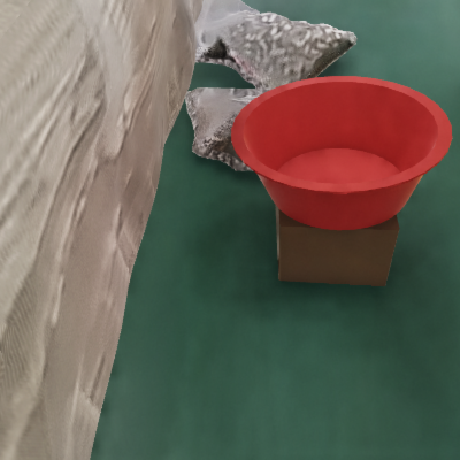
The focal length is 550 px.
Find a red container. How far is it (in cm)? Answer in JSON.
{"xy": [319, 166], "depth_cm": 46.8}
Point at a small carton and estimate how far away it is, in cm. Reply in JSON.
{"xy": [303, 260], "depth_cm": 45.8}
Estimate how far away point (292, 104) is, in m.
0.458
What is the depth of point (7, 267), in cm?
27.1
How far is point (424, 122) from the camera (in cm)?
41.5
